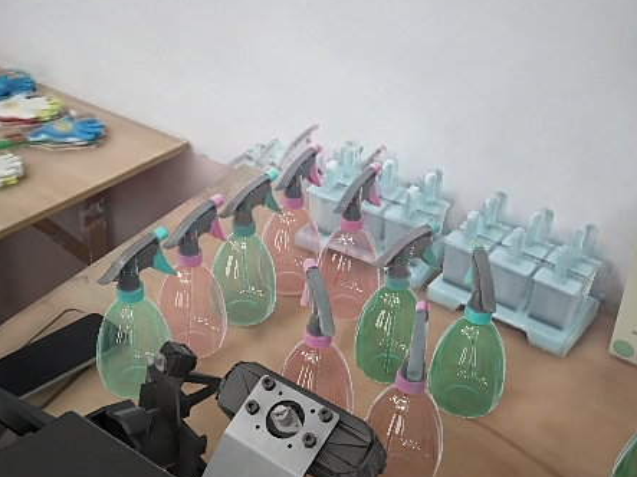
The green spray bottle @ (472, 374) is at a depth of 40 inches.
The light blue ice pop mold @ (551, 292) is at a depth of 45 inches.
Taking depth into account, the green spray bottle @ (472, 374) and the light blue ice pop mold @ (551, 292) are 8 inches apart.
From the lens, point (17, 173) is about 58 inches away.
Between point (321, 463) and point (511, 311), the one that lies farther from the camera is point (511, 311).
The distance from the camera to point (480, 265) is 39 inches.
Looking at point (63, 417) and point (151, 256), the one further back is point (151, 256).
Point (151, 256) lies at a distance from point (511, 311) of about 19 inches.
